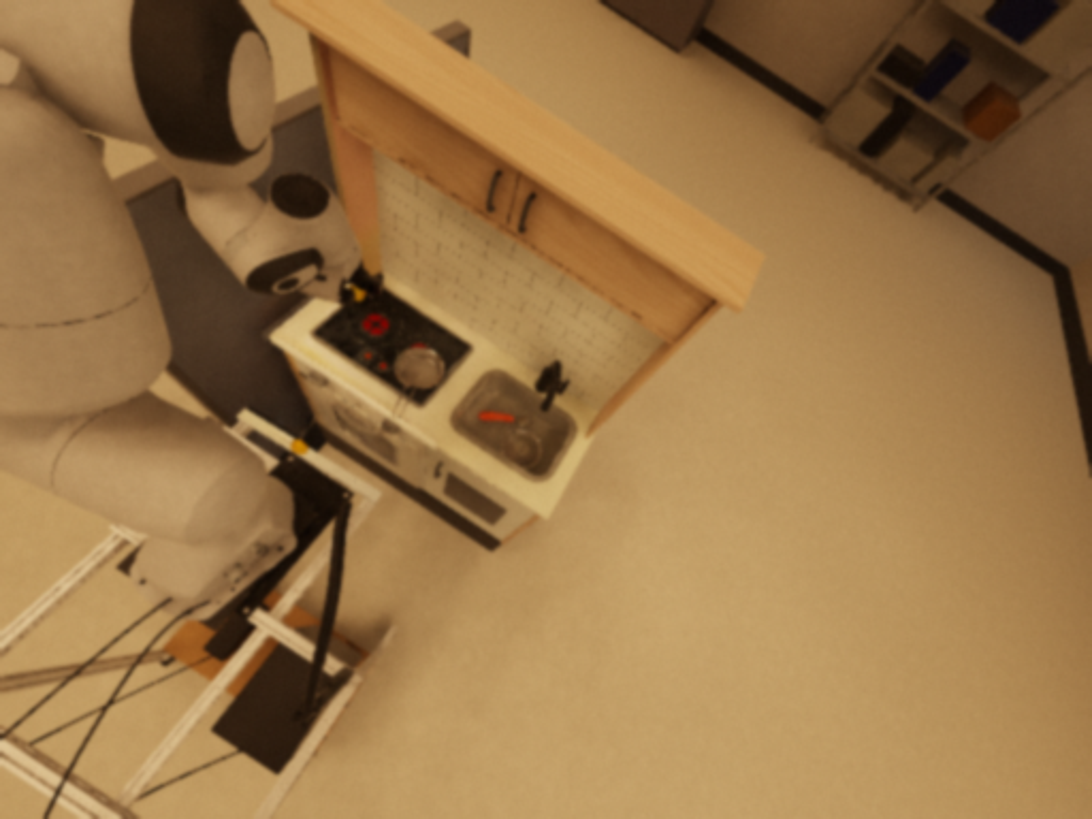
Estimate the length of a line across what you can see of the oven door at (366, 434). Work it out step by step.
Actual span ≈ 33.3 cm
Opposite edges: (307, 395), (417, 468)
Span in the image = sqrt((417 - 307)^2 + (468 - 395)^2) = 132 px
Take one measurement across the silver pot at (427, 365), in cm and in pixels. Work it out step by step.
Actual span ≈ 9.5 cm
Opposite edges: (399, 379), (443, 363)
Span in the image = sqrt((443 - 399)^2 + (379 - 363)^2) = 47 px
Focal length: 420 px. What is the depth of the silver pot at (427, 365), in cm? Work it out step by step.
Depth = focal length * actual span / span in the image = 420 * 9.5 / 47 = 84.9 cm
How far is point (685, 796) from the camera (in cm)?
129.2
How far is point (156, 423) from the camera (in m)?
0.372
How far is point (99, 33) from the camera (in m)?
0.216
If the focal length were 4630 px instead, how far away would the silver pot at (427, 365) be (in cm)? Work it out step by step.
Depth = focal length * actual span / span in the image = 4630 * 9.5 / 47 = 935.9 cm
